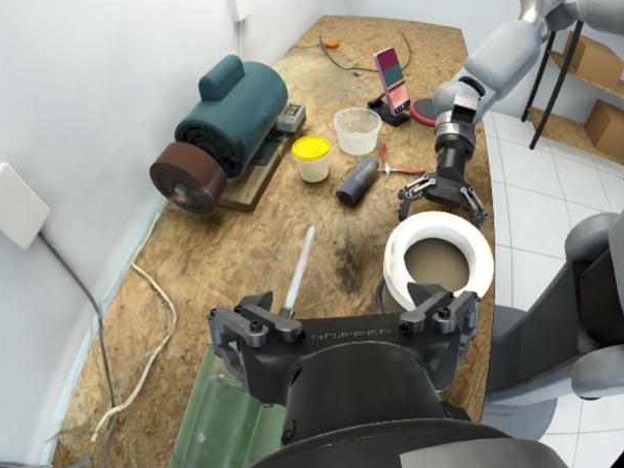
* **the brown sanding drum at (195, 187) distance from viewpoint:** 502 mm.
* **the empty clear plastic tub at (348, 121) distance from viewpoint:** 693 mm.
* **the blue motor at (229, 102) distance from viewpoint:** 531 mm.
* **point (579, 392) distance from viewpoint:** 264 mm.
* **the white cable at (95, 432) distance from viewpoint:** 354 mm.
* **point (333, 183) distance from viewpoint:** 637 mm.
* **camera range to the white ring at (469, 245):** 288 mm.
